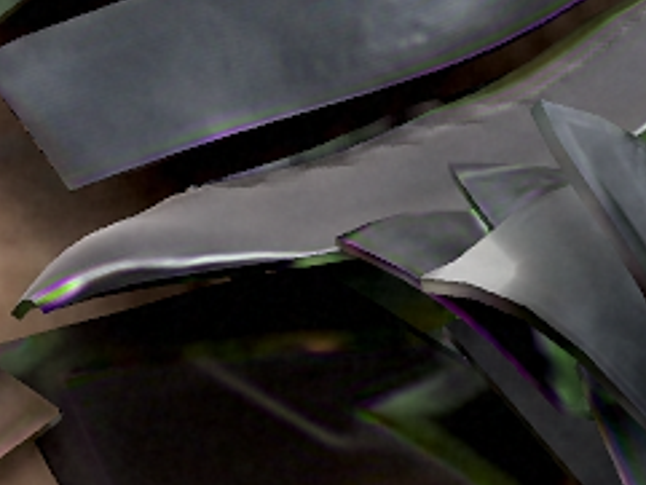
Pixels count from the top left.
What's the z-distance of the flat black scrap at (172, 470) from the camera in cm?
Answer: Maybe 30.2 centimeters.
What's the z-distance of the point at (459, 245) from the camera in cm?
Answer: The depth is 28.3 centimeters.
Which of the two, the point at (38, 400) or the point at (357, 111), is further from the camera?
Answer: The point at (357, 111) is farther.
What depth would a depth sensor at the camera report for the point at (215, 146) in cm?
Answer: Roughly 34.3 centimeters.
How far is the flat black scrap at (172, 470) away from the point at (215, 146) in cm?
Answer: roughly 5.9 centimeters
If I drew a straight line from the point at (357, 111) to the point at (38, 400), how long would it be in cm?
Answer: Close to 7.3 centimeters.
